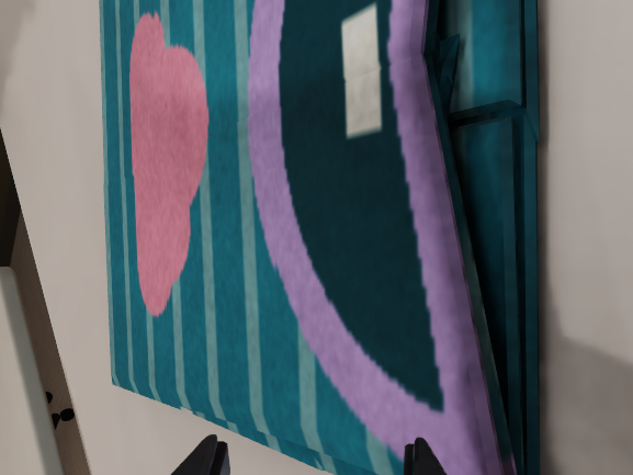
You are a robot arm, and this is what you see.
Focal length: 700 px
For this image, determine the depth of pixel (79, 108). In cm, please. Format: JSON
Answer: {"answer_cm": 39.9}
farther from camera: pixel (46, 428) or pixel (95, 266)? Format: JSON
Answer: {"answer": "pixel (46, 428)"}
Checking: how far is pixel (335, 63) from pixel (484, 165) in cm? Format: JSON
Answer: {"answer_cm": 4.3}
